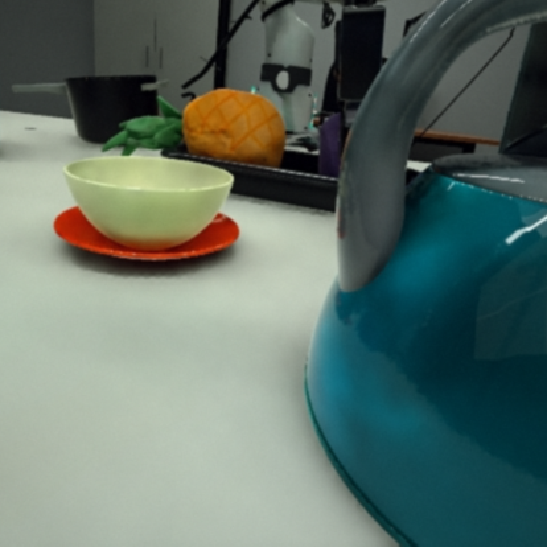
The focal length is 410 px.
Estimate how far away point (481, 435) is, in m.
0.07
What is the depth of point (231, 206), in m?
0.33
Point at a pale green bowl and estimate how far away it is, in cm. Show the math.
Location: (142, 205)
Edges: (73, 199), (220, 208)
Size in pixels = √((220 - 73)² + (208 - 199)²) = 147 px
Actual size ≈ 6.6 cm
Depth = focal length × actual size / size in pixels = 410 × 6.6 / 147 = 18.4 cm
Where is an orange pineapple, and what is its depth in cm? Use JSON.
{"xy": [250, 142], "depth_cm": 35.3}
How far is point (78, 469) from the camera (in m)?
0.10
